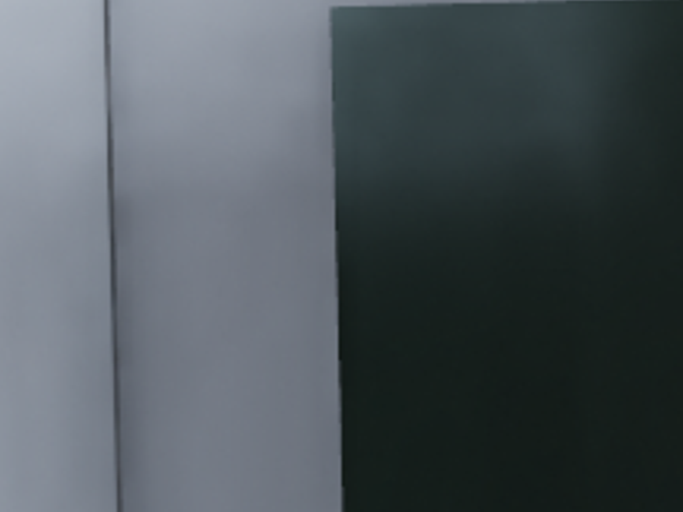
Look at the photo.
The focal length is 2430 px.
What depth does the camera see the spot at (x=573, y=58) at in m? Answer: It's roughly 0.089 metres from the lens.
Judge whether the spot at (x=381, y=279) lies more than 0.04 metres away from the camera. (yes/no) Answer: yes
Please compute the straight-line distance between the spot at (x=42, y=254) and the spot at (x=482, y=431). (in m) Answer: Approximately 0.017 metres.
What's the depth to the spot at (x=415, y=301) in m? Answer: It's about 0.089 metres away.
Need depth of the spot at (x=346, y=55) from the camera. (in m) Answer: I'd estimate 0.088 metres.
Please determine how far apart the spot at (x=415, y=301) and the spot at (x=251, y=387) are. (in m) Answer: About 0.007 metres.
Give me the depth of the spot at (x=251, y=387). (in m) Answer: Roughly 0.089 metres.
